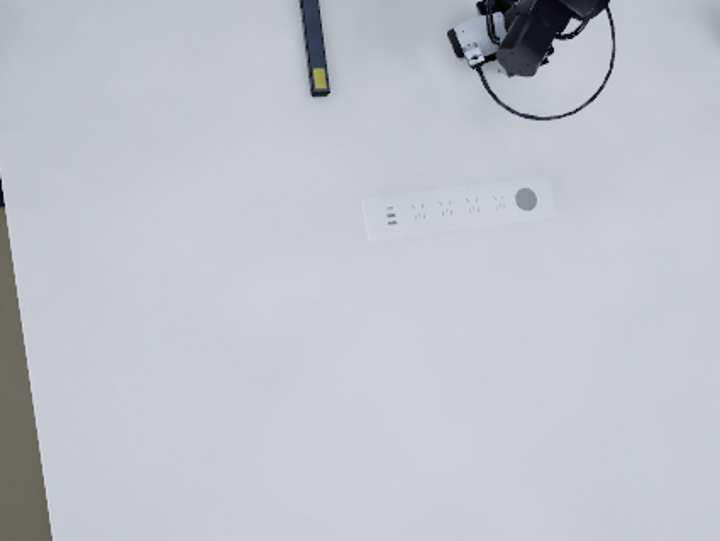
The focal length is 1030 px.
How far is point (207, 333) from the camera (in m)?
1.27
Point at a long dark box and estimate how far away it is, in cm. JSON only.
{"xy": [314, 16], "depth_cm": 140.6}
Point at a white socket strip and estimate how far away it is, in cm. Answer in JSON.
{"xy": [378, 219], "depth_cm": 138.5}
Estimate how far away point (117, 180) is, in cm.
127.4
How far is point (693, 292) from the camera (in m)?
1.55
